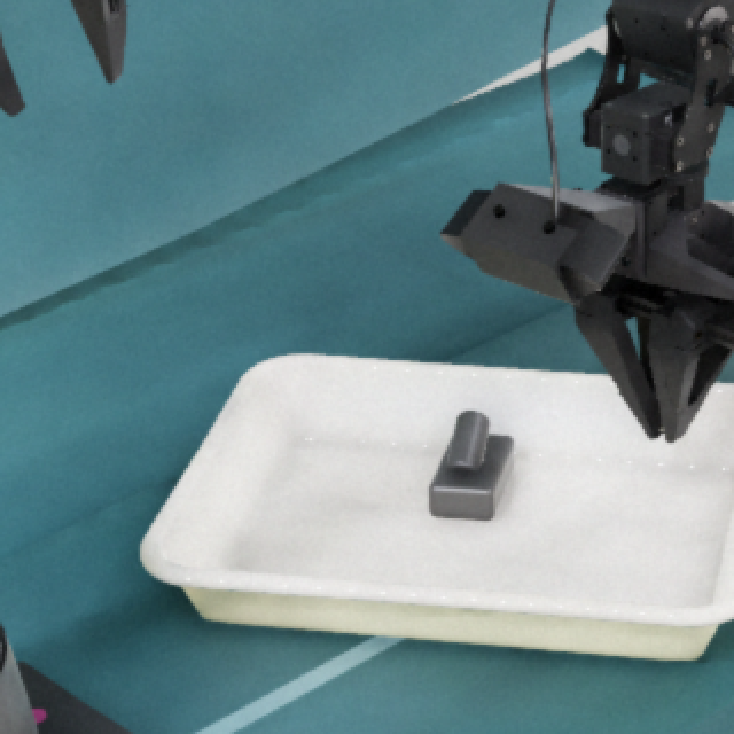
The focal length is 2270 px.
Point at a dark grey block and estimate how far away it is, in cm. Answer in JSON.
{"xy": [471, 471], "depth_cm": 116.5}
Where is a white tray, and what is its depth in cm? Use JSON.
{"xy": [634, 556], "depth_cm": 113.6}
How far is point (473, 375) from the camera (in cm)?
121.7
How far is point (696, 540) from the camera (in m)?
1.15
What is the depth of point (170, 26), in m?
1.39
